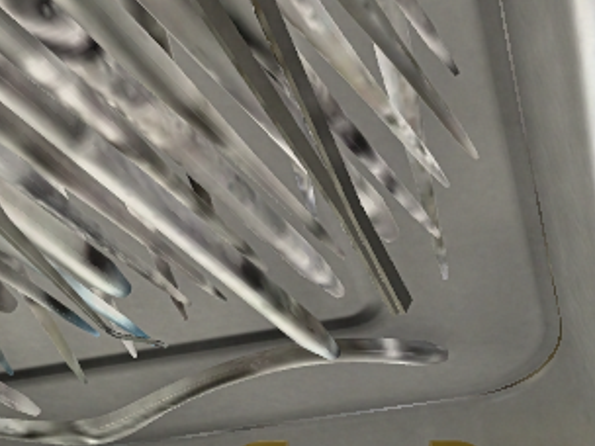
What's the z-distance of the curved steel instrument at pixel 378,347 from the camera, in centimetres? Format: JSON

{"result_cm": 18.0}

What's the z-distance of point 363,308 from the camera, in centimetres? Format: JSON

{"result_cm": 17.7}

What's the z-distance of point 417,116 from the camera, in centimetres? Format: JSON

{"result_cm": 13.5}

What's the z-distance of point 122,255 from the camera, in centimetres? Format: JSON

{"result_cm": 15.6}

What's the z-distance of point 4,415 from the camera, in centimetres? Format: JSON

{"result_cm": 21.4}

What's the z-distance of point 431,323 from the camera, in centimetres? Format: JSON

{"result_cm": 18.0}

